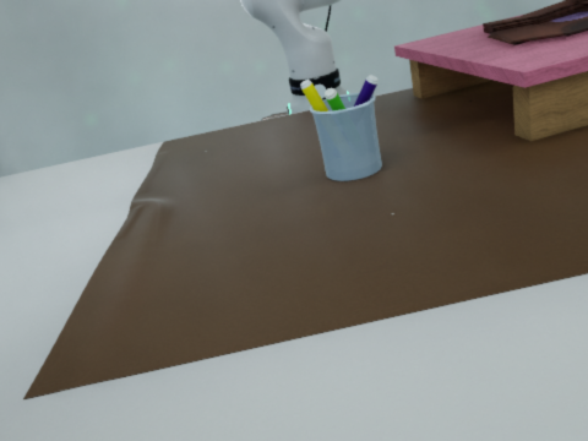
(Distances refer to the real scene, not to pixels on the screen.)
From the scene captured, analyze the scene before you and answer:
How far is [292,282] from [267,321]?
65 mm

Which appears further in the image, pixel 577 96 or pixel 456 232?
pixel 577 96

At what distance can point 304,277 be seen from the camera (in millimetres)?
555

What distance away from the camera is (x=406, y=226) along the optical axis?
1.999 feet

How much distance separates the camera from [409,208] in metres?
0.65

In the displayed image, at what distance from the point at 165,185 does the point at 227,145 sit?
19.5 centimetres

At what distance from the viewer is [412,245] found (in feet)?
1.86

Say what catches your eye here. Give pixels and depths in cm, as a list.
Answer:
- yellow pen (306, 85): 74.0 cm
- light blue pen cup (343, 142): 74.6 cm
- purple pen (370, 82): 74.2 cm

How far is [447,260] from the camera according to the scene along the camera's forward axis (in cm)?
52.6

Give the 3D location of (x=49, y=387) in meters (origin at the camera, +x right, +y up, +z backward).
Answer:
(-0.207, -0.142, -0.478)

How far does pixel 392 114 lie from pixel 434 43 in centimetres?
15.6

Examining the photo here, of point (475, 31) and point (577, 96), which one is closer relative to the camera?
point (577, 96)

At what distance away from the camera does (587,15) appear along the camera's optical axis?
3.024ft

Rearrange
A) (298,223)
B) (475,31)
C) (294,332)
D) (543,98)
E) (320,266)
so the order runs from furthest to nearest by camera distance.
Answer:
(475,31)
(543,98)
(298,223)
(320,266)
(294,332)

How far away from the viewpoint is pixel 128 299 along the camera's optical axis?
0.59m

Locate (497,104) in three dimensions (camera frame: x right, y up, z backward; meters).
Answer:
(0.355, 0.201, -0.952)

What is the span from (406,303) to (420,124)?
53.4cm

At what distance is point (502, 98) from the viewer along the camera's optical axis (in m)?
0.98
